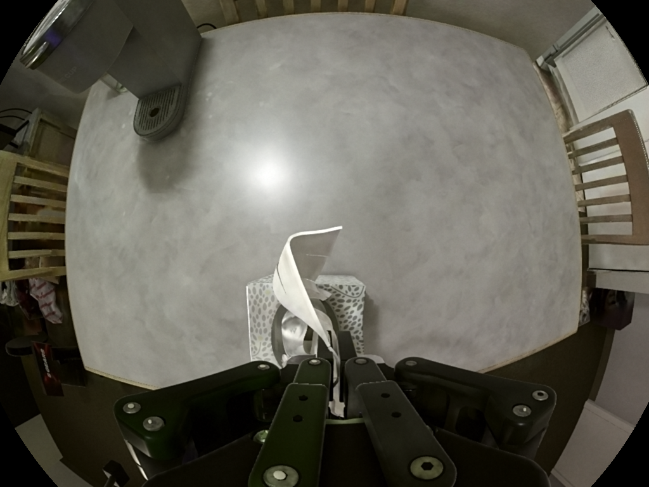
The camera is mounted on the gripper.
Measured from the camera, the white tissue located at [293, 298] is 0.135 m away.
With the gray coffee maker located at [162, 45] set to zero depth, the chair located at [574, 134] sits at 0.246 m.
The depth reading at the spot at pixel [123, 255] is 0.355 m.
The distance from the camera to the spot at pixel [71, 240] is 0.355 m.
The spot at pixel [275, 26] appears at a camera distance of 0.367 m.
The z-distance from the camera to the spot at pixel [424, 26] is 0.369 m.
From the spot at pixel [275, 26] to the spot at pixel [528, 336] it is 0.810 m.
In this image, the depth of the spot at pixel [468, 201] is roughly 0.359 m.
